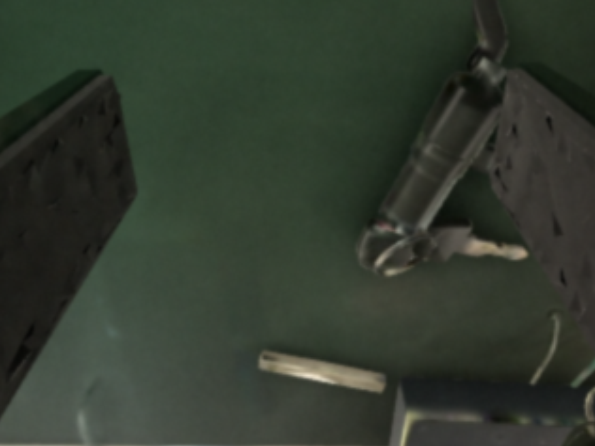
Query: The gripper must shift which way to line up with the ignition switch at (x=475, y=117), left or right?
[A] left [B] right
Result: [B] right
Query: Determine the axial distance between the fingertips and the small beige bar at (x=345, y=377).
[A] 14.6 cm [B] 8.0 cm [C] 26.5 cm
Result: [B] 8.0 cm
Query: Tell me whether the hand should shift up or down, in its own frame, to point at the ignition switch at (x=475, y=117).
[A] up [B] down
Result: [B] down
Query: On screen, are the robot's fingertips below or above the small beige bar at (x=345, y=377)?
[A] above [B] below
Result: [A] above
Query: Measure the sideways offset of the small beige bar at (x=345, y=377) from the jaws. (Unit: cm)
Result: right by 1.1 cm
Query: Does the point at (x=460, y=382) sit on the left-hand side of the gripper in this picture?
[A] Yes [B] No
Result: [B] No
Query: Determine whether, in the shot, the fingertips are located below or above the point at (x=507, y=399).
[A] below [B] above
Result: [B] above
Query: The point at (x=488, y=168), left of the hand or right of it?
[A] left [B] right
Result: [B] right
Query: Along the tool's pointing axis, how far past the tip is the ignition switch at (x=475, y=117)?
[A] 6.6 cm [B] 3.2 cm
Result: [A] 6.6 cm
